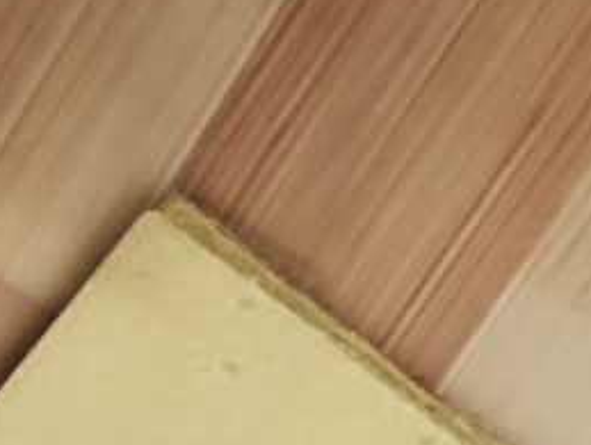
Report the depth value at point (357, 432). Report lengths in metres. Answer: Roughly 0.243 m
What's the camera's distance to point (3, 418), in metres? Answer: Roughly 0.242 m
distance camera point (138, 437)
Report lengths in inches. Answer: Roughly 9.6 in
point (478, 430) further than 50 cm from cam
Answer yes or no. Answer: No
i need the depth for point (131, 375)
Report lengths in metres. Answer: Roughly 0.240 m
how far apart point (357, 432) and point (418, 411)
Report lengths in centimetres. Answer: Roughly 1.2 cm
